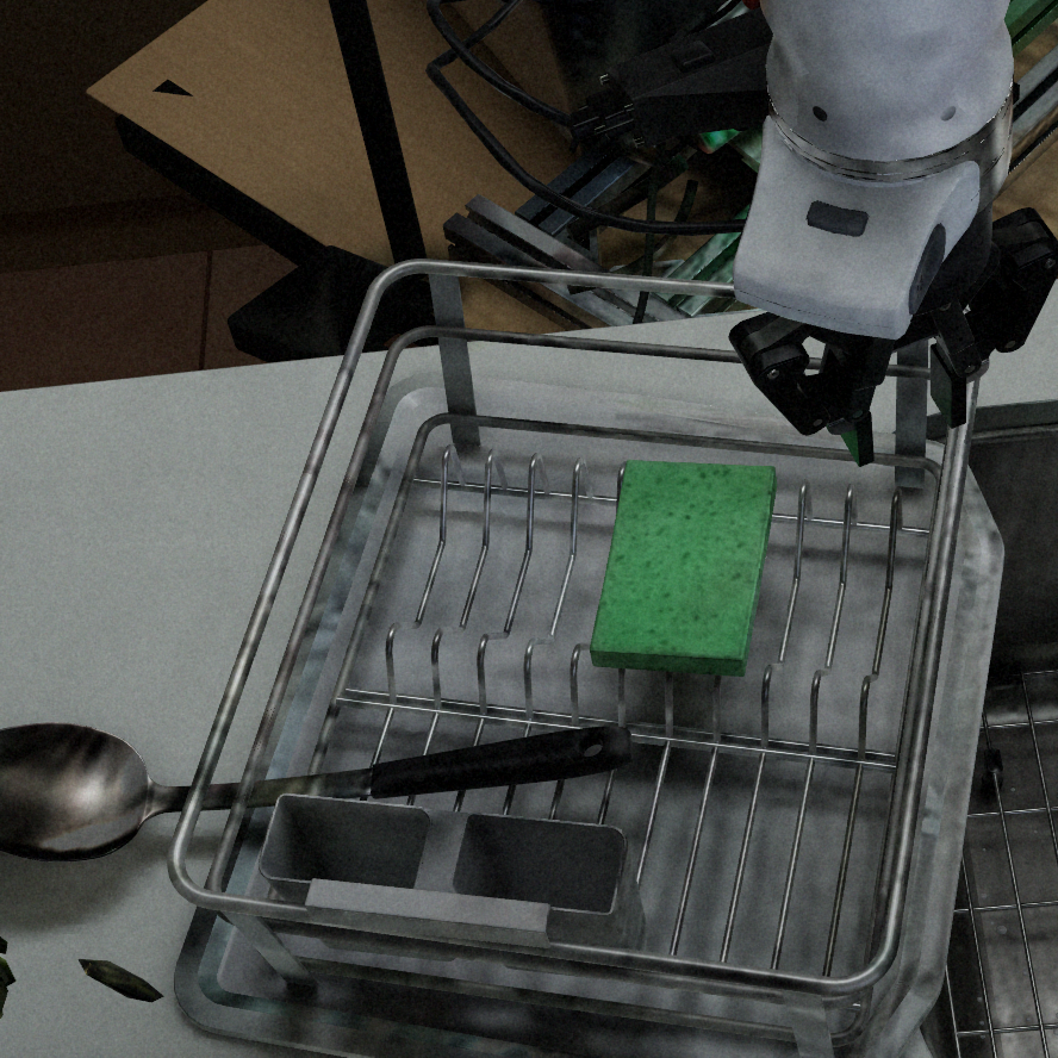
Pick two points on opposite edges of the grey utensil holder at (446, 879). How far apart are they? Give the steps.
True span ~ 16.4 cm
Edge pixels: (261, 854), (639, 892)
Span in pixels = sqrt((639 - 261)**2 + (892 - 854)**2) = 380 px
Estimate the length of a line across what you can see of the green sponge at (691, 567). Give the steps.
True span ~ 7.7 cm
Edge pixels: (609, 553), (761, 579)
Span in pixels = sqrt((761 - 609)**2 + (579 - 553)**2) = 154 px
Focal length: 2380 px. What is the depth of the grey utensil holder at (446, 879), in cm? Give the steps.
Depth = focal length * true span / span in pixels = 2380 * 16.4 / 380 = 102.7 cm
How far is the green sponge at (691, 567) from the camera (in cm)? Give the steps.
Depth = focal length * true span / span in pixels = 2380 * 7.7 / 154 = 119.0 cm
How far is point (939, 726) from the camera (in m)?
1.18
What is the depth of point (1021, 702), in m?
1.47
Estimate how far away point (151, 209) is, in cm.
267.5
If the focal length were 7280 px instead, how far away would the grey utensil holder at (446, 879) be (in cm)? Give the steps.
Depth = focal length * true span / span in pixels = 7280 * 16.4 / 380 = 314.2 cm
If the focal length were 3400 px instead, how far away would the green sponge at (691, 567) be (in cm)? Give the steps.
Depth = focal length * true span / span in pixels = 3400 * 7.7 / 154 = 170.0 cm
